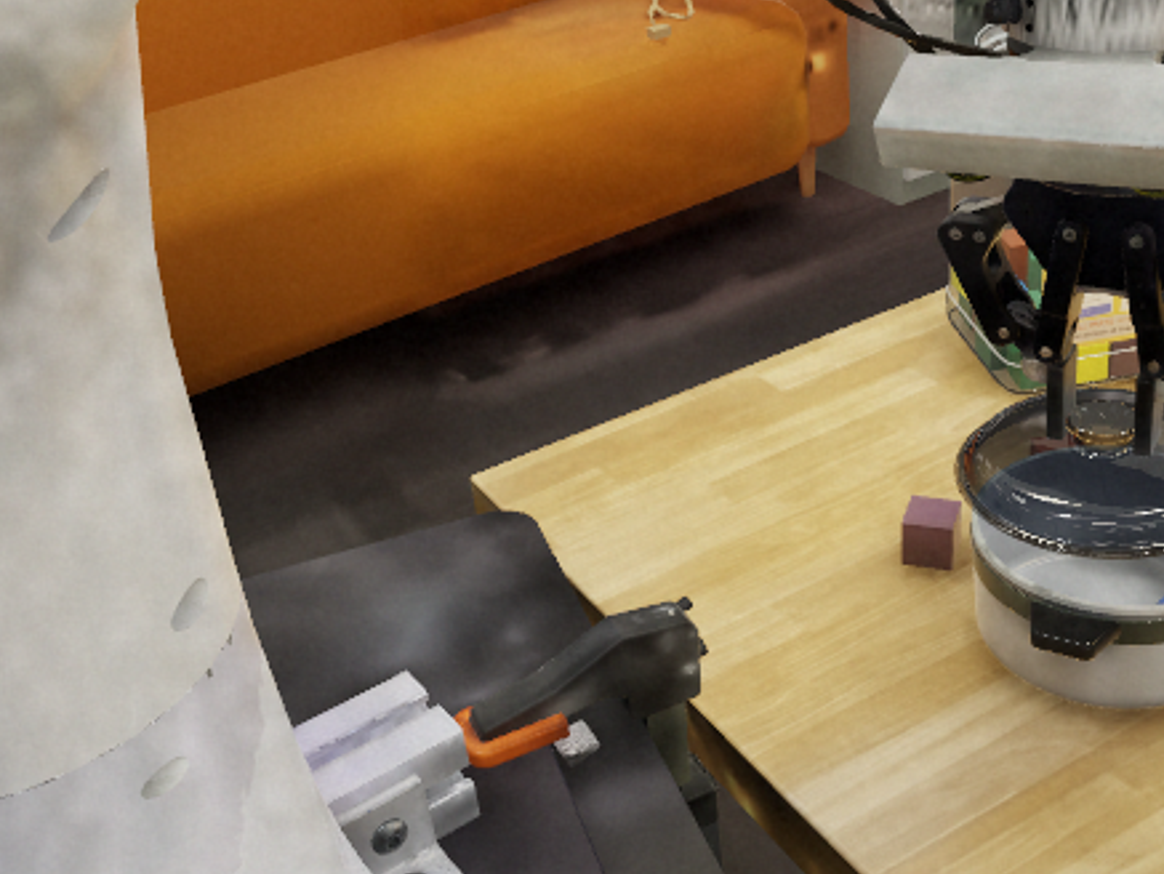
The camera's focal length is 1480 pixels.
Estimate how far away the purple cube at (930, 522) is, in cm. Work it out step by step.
Physical size ≈ 3.4 cm
Endpoints: (930, 498), (930, 566)
Size in the image = 566 - 498 = 68 px
Distance = focal length * physical size / size in the image = 1480 * 3.4 / 68 = 74.0 cm
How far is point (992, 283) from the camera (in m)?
0.612
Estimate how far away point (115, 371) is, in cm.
29.0
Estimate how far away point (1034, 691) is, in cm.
65.7
